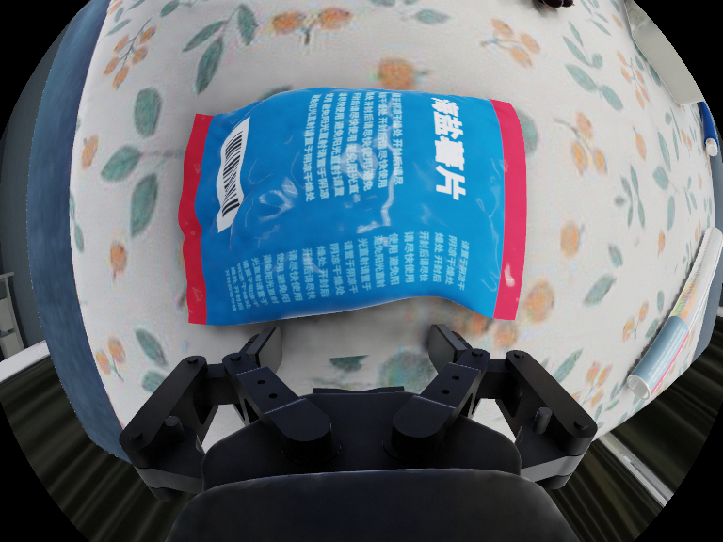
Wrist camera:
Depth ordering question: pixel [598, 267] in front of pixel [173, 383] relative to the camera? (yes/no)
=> No
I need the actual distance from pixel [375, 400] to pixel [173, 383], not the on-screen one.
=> 7.2 cm
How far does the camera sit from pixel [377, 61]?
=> 11.8 cm
